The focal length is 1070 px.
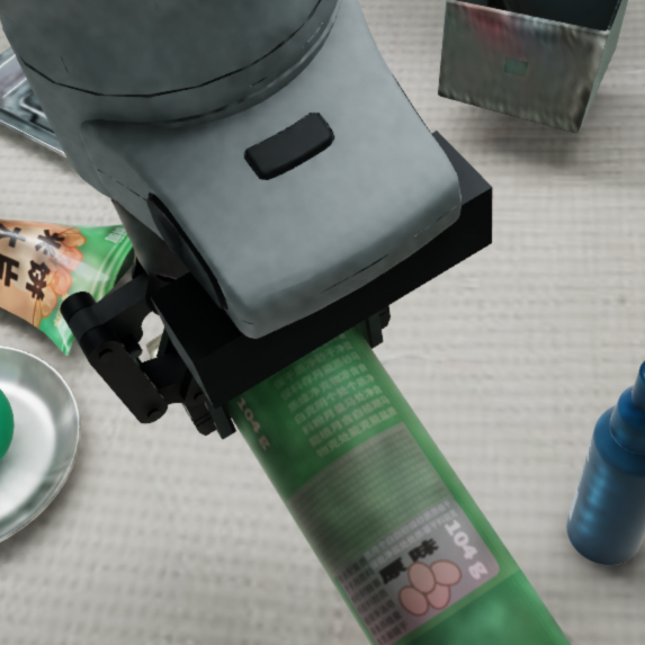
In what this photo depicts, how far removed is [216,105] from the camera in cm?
25.4

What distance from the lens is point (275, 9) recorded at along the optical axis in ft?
0.802

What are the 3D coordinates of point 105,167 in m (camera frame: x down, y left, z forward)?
(-0.039, 0.055, 0.269)

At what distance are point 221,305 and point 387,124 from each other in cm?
6.0

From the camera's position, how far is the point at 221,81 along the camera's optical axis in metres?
0.249

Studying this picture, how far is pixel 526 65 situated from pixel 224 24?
1.583 feet

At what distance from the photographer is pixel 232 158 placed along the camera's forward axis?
0.833 feet

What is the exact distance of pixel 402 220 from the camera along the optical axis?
25.3 cm

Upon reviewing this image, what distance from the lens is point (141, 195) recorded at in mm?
266

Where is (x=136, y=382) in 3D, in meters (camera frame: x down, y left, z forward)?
(0.021, 0.065, 0.373)

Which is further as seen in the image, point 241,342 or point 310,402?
point 310,402

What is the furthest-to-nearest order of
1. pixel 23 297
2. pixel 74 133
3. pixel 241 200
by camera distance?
1. pixel 23 297
2. pixel 74 133
3. pixel 241 200

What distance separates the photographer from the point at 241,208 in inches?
9.85

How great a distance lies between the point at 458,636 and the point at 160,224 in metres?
0.197

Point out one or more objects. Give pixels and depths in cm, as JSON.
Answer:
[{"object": "blue bottle", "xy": [600, 520], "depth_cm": 53.7}, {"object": "open box", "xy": [534, 29], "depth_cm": 66.1}, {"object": "snack bag", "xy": [61, 258], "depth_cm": 66.4}]

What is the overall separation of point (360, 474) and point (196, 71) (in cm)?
19.6

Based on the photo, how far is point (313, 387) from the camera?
0.409m

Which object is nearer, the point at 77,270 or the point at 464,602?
the point at 464,602
